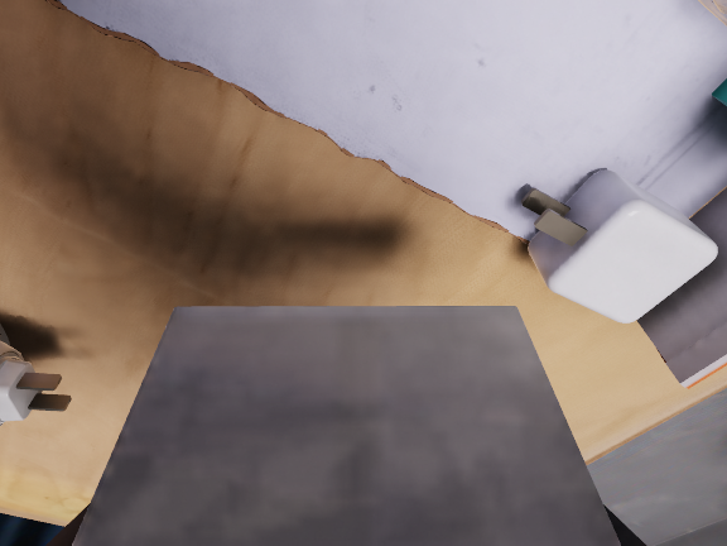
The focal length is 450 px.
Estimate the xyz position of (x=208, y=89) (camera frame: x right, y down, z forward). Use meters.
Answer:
(-0.042, -0.050, 0.121)

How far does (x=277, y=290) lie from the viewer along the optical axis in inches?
6.58

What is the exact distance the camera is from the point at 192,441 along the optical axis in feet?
0.223

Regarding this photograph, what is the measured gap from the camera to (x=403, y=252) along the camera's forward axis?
15.8cm

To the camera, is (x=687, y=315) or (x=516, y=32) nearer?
(x=516, y=32)

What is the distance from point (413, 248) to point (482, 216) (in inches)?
1.01

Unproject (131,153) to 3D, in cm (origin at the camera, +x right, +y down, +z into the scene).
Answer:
(-6.9, -3.6, 13.2)

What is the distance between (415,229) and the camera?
0.500 ft

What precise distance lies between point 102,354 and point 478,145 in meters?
0.170

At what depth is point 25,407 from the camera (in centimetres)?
15.6

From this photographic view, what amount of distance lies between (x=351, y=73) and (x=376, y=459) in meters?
0.095

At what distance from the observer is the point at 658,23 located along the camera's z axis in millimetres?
114

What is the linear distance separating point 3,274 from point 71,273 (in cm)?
2.5

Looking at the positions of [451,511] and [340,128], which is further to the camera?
[340,128]

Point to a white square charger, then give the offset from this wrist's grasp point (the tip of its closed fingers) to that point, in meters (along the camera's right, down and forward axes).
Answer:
[649,249], offset (0.083, -0.041, 0.046)

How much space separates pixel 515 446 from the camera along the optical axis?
0.227ft

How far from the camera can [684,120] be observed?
0.130 metres

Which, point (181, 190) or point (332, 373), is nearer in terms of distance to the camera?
point (332, 373)
